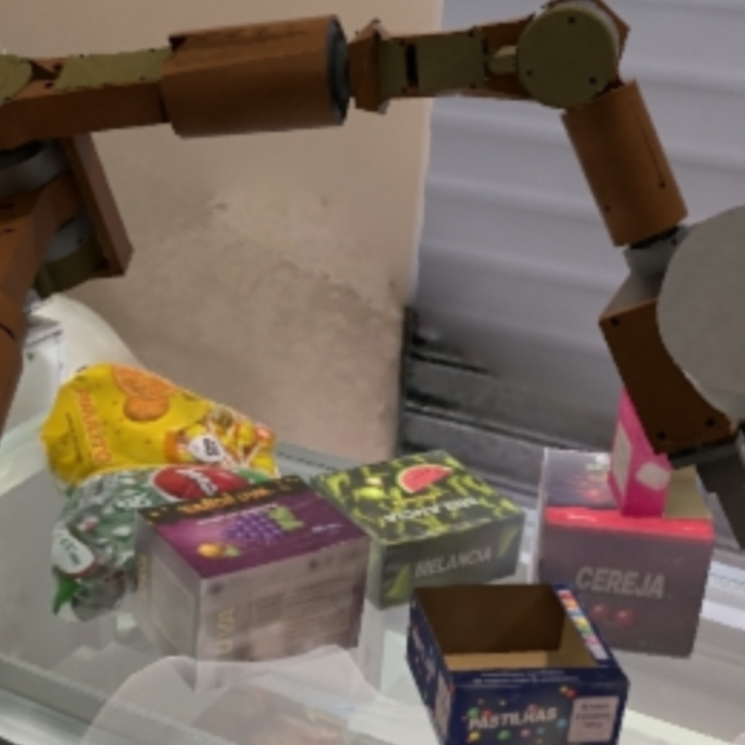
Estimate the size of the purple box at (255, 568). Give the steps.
Actual span ≈ 16.7 cm
Endpoints: (137, 568), (366, 568)
Span in pixels = 366 − 137 = 229 px
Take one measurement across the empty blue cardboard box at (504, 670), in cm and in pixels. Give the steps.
Actual span ≈ 14.5 cm
Endpoints: (413, 673), (621, 668)
Span in pixels = √((621 − 413)² + (673 − 668)²) = 208 px
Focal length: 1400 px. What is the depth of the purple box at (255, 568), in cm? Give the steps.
Depth = focal length × actual span ÷ span in pixels = 1400 × 16.7 ÷ 229 = 102.1 cm
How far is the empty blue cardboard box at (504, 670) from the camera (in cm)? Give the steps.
Depth = focal length × actual span ÷ span in pixels = 1400 × 14.5 ÷ 208 = 97.6 cm
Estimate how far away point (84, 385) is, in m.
1.189
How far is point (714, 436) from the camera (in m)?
0.745
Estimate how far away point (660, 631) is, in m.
1.031
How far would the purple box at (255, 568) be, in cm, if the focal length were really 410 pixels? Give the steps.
Depth = focal length × actual span ÷ span in pixels = 410 × 16.7 ÷ 229 = 29.9 cm
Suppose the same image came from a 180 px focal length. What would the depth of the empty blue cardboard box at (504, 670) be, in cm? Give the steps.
Depth = focal length × actual span ÷ span in pixels = 180 × 14.5 ÷ 208 = 12.5 cm
